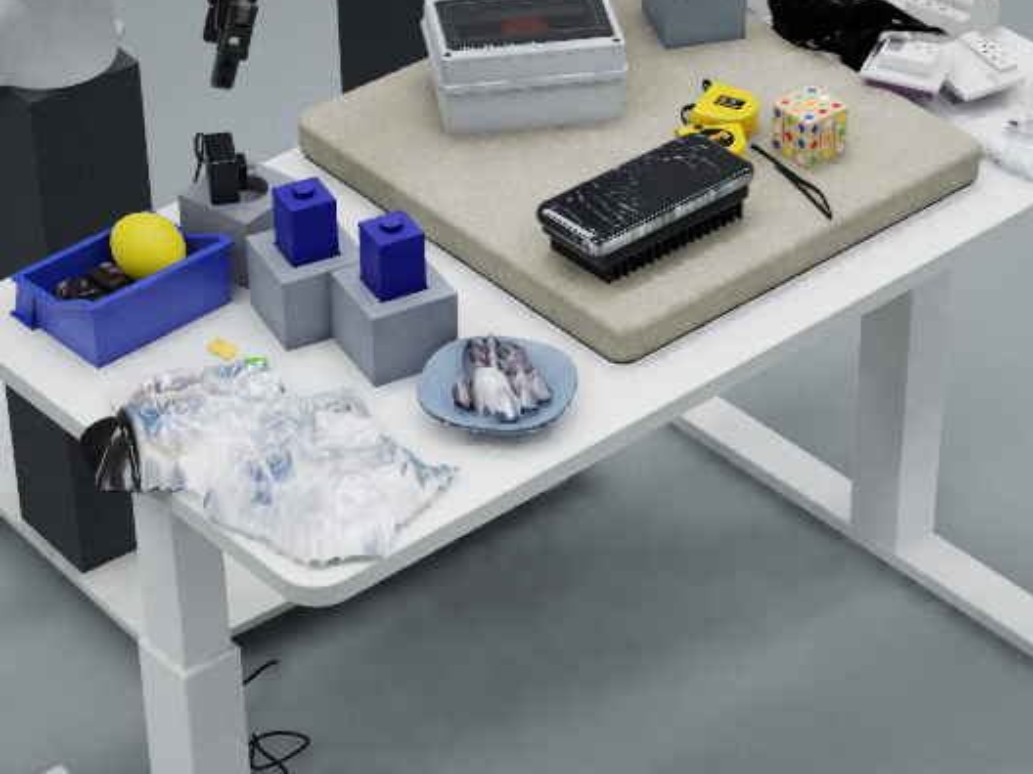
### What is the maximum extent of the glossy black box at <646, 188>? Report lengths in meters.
0.21

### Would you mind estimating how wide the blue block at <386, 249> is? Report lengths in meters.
0.06

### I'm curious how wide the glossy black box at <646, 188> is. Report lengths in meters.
0.10

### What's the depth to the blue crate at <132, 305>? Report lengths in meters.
3.28

